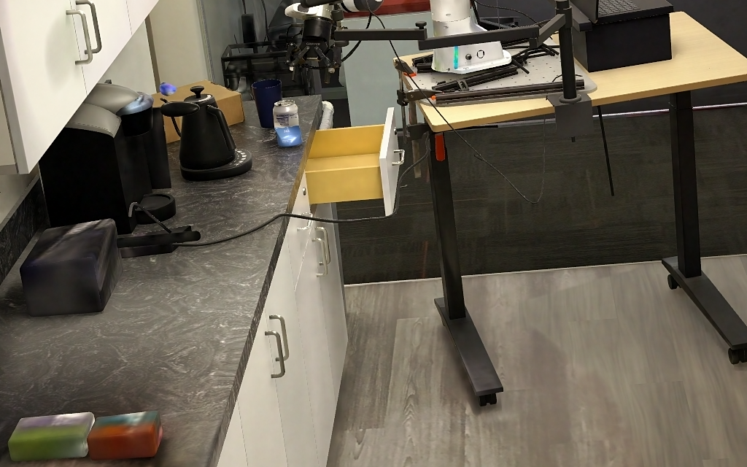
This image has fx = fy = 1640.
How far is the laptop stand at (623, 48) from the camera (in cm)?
464.1
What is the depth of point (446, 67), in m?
4.558
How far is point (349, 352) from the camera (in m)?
5.118
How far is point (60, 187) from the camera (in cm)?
381.4
